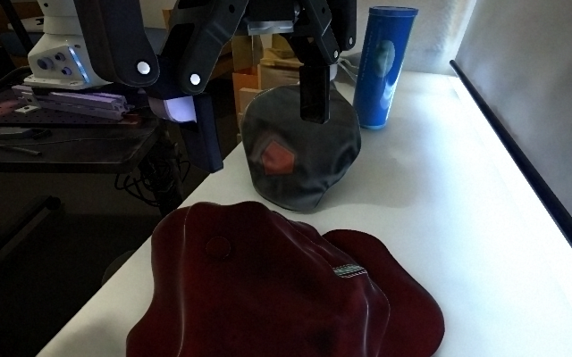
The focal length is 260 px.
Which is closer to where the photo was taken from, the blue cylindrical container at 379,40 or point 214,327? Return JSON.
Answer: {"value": "point 214,327"}
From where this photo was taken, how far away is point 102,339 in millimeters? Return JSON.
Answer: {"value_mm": 215}
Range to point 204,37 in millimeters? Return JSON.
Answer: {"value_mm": 99}
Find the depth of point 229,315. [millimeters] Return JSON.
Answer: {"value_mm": 133}
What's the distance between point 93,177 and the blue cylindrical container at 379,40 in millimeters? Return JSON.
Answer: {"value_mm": 1858}
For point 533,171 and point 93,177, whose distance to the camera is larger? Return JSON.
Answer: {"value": "point 93,177"}
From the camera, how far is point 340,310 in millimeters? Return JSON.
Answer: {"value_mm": 171}
